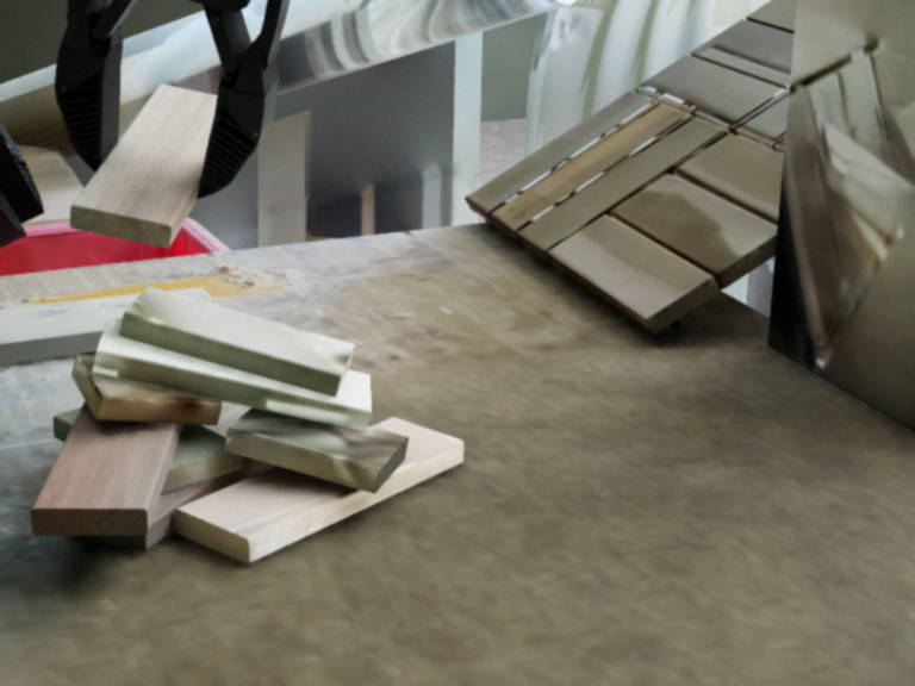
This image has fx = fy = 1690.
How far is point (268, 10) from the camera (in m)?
0.762
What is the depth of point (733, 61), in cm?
122.2
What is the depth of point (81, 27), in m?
0.776
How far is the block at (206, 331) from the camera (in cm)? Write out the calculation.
Physical span ≈ 10.7 cm
Opposite edges: (127, 309), (347, 371)
Span in the image = √((347 − 127)² + (371 − 309)²) = 229 px
Depth = focal length × physical span / span in the image = 1690 × 10.7 / 229 = 79.0 cm
